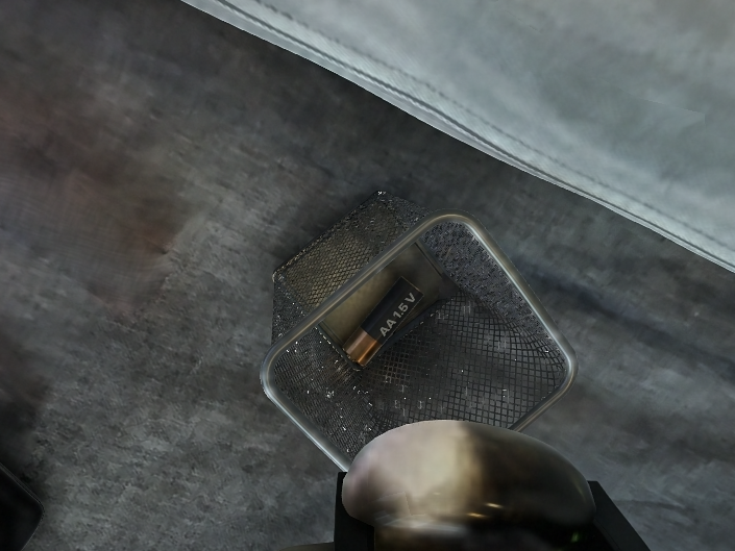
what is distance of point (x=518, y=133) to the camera 209 millimetres
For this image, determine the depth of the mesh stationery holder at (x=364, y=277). 250 millimetres
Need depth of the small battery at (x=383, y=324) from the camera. 354 millimetres
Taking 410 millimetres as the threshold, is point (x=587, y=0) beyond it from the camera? no
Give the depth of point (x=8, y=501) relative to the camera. 326 millimetres
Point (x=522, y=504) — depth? 129 millimetres
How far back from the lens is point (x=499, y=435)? 139 millimetres
